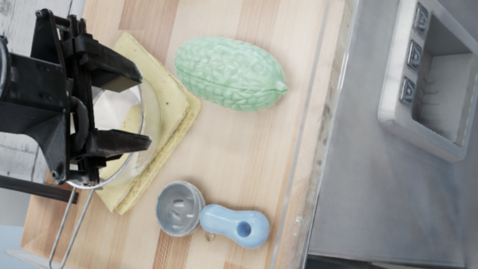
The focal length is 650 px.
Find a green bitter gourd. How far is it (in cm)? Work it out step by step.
Pixel: (234, 62)
Edge pixels: (222, 106), (239, 40)
Apparent span = sqrt((239 - 222)**2 + (106 - 40)**2) = 68 px
Physical span ~ 4.2 cm
Distance = focal length * physical span / apparent span = 650 * 4.2 / 68 = 40.1 cm
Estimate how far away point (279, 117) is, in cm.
40.8
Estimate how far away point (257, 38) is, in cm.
42.9
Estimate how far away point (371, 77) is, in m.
0.478
